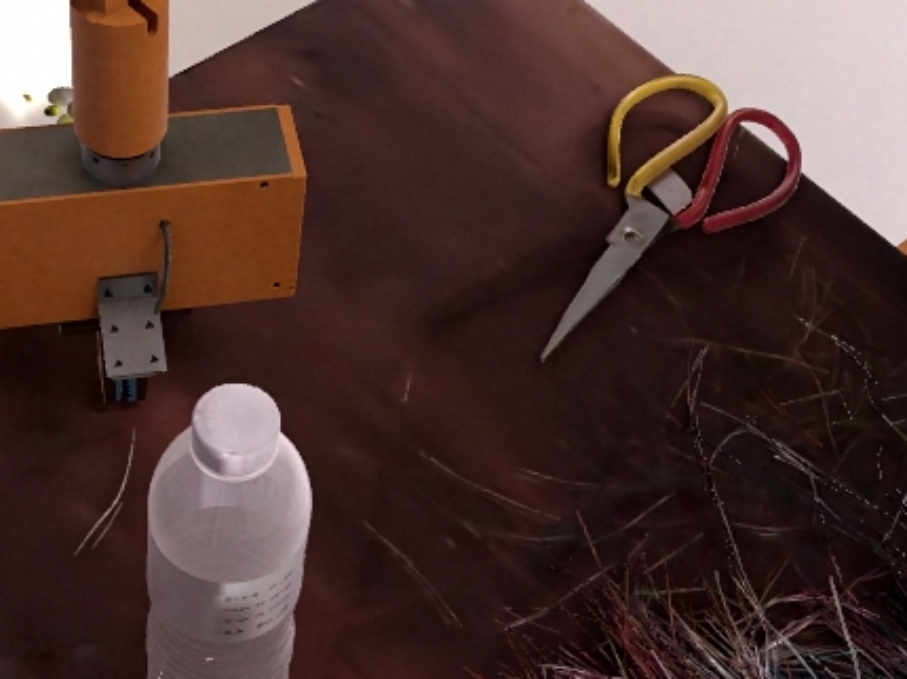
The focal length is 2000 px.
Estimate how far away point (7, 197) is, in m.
0.851
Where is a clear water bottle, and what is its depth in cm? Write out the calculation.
Position in the image: (228, 673)
Edge pixels: (147, 584), (299, 595)
Span in the image = √((299 - 147)² + (595 - 584)²) = 152 px
Actual span ≈ 6.1 cm
Distance = focal length · actual span / span in the image = 2000 · 6.1 / 152 = 80.3 cm
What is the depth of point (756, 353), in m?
1.061
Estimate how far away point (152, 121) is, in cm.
83.7
